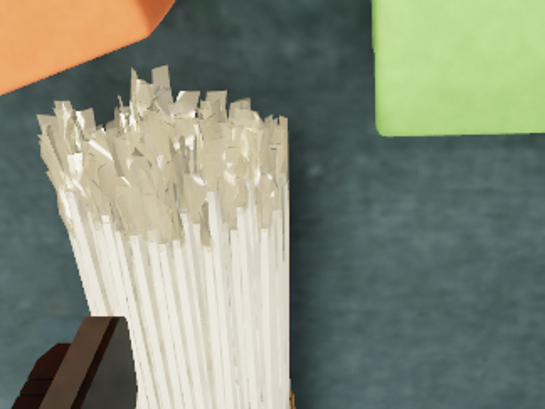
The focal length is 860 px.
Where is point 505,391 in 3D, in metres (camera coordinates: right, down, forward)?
(0.086, 0.069, 0.309)

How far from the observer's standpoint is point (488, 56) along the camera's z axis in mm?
185

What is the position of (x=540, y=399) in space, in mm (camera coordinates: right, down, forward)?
(100, 73, 309)

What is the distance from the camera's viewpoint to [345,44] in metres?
0.259

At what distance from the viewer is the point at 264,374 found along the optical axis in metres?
0.266

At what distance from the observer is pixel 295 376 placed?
314mm

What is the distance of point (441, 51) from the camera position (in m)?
0.186

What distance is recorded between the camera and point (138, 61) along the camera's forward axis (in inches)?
10.53

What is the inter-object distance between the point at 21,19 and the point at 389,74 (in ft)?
0.262

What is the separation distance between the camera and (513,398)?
310 millimetres

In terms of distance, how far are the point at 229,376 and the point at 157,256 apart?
0.151 ft

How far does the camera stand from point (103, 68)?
10.61 inches

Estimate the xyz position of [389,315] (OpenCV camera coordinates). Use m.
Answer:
(0.041, 0.039, 0.299)

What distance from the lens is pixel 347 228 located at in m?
0.285
